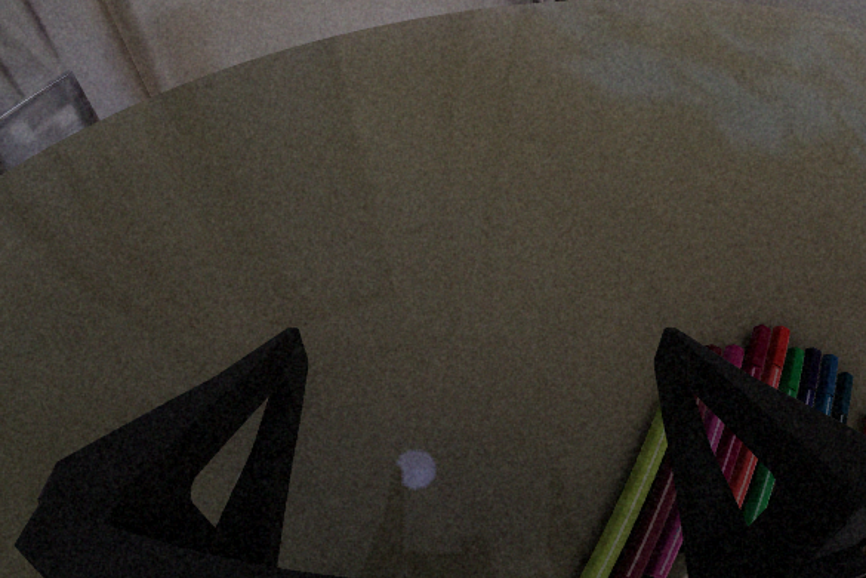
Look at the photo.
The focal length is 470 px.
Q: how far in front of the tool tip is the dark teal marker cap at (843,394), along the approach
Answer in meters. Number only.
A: 0.033
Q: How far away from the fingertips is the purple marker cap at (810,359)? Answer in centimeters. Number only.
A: 20.5
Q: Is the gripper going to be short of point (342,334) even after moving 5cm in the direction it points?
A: Yes
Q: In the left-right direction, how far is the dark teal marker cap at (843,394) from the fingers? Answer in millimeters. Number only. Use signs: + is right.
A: 202
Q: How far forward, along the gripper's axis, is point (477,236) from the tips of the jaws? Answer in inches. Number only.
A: 5.5
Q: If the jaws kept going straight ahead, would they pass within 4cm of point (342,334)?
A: No
